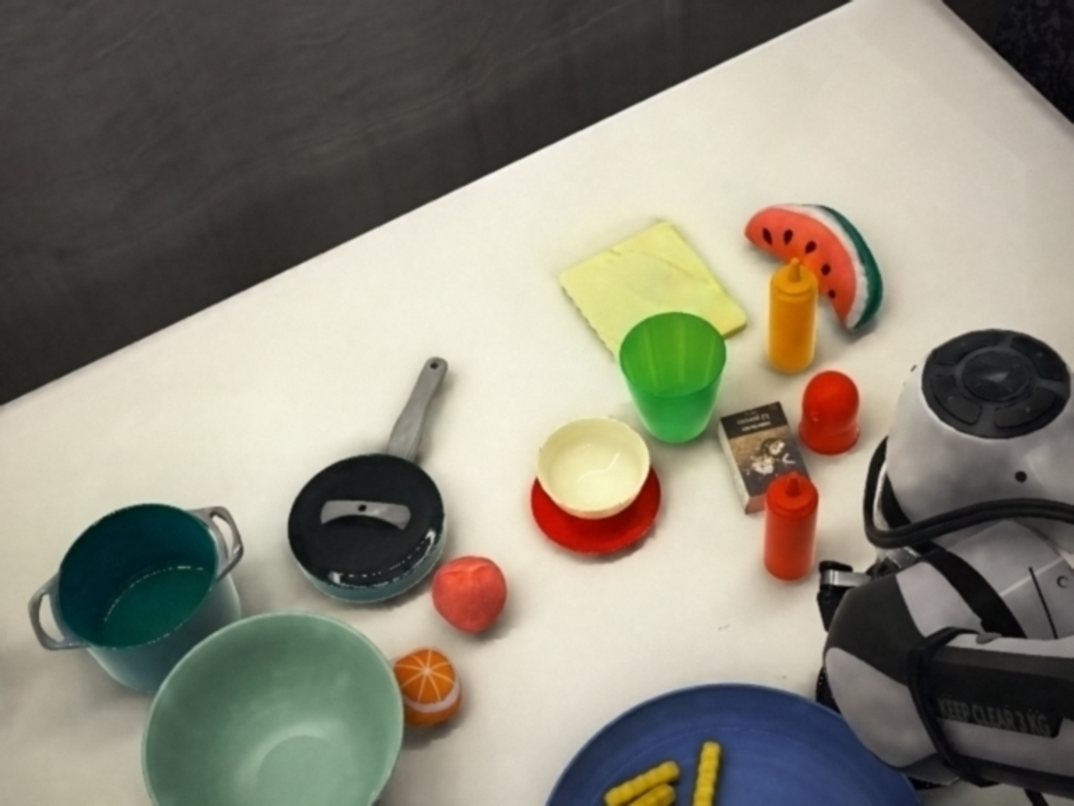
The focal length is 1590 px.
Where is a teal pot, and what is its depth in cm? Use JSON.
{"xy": [171, 560], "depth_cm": 117.0}
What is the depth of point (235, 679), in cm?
106.3
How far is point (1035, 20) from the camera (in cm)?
169.6
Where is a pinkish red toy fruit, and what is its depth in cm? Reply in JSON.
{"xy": [462, 581], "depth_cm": 108.4}
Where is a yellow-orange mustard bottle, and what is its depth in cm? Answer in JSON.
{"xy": [800, 301], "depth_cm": 114.5}
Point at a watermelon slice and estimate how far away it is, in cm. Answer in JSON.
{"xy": [813, 235], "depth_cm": 123.0}
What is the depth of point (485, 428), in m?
1.22
